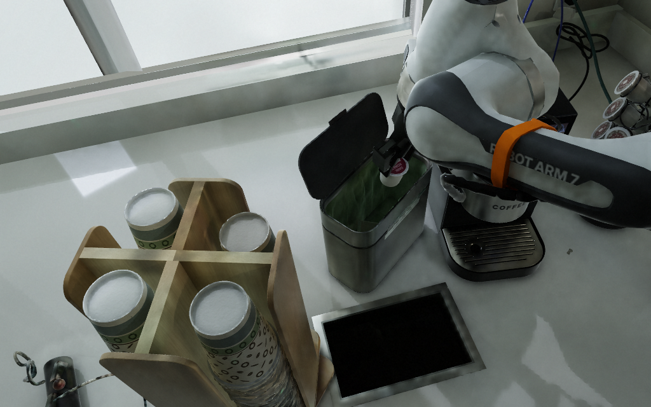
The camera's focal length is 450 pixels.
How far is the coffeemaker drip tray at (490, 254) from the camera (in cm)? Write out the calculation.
Real size ≈ 21.0 cm
Edges: (445, 256), (544, 244)
Size in pixels = √((544 - 445)² + (256 - 244)²) = 100 px
Distance = focal length · real size / size in pixels = 450 · 21.0 / 100 = 94.5 cm
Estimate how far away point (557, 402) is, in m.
0.786
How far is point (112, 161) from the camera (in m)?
1.257
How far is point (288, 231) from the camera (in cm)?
106.1
